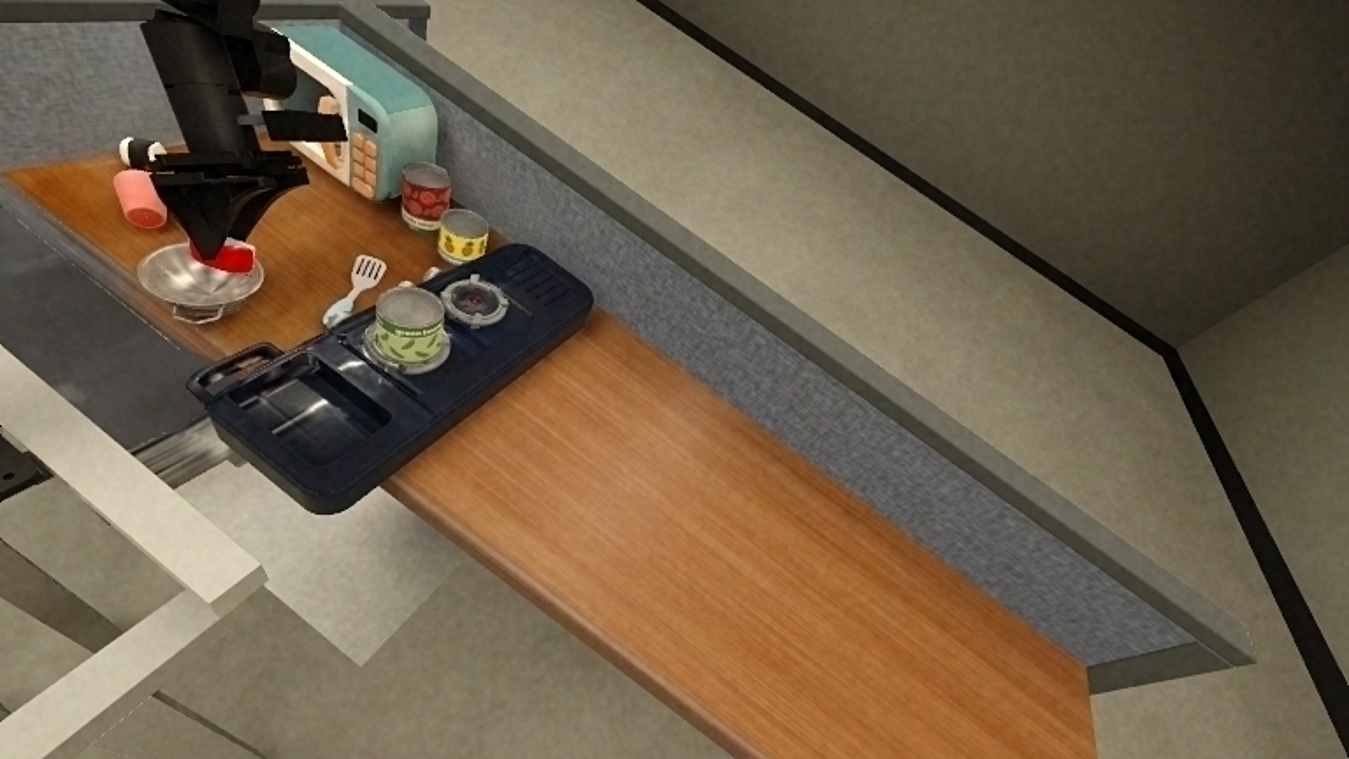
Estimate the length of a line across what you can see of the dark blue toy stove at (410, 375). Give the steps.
Actual size ≈ 42.8 cm
Endpoints: (240, 454), (591, 292)
Size in the image = sqrt((591 - 240)^2 + (454 - 292)^2) = 387 px
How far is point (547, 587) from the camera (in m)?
0.511
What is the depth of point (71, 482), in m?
0.414
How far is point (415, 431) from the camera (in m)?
0.511
